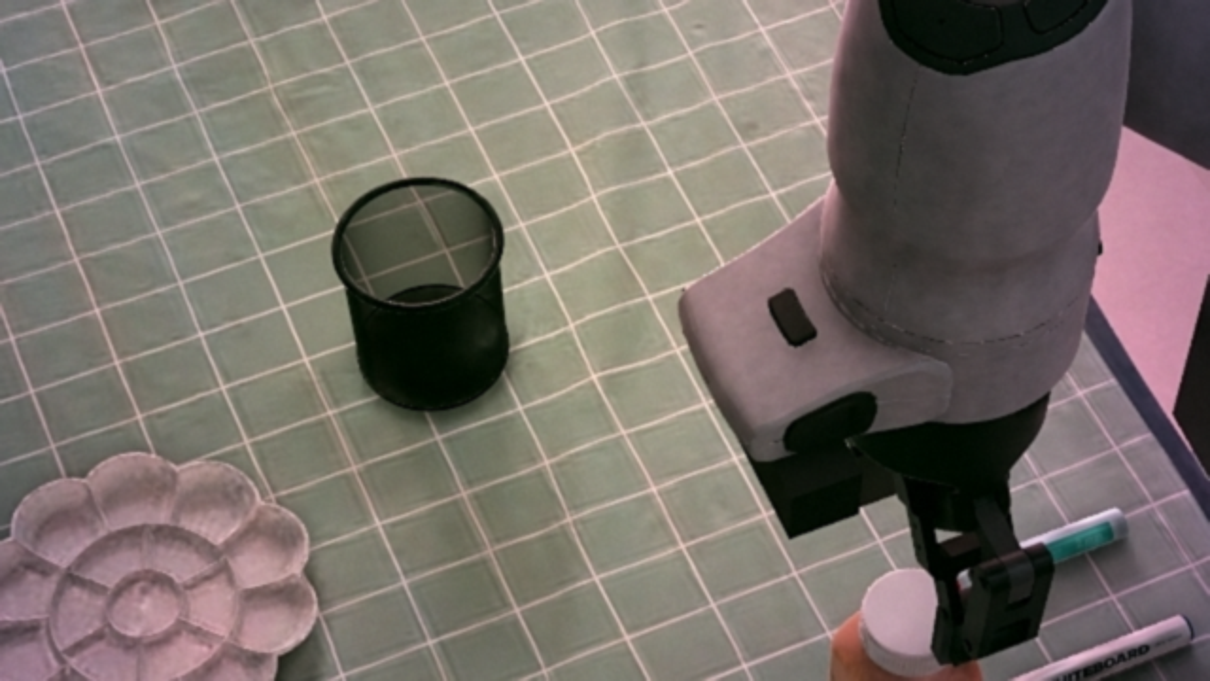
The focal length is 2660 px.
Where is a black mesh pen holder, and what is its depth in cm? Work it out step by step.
Position in the image: (413, 277)
Edges: (400, 178), (457, 406)
Size in pixels = sqrt((457 - 400)**2 + (406 - 178)**2) = 235 px
Actual size ~ 12.8 cm
Distance from the camera = focal length * actual size / size in pixels = 2660 * 12.8 / 235 = 144.9 cm
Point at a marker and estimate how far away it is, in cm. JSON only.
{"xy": [1084, 534], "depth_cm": 137.2}
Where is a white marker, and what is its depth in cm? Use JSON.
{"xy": [1169, 636], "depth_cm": 133.8}
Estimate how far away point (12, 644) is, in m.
1.37
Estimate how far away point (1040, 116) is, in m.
0.74
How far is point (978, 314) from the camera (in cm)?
81.5
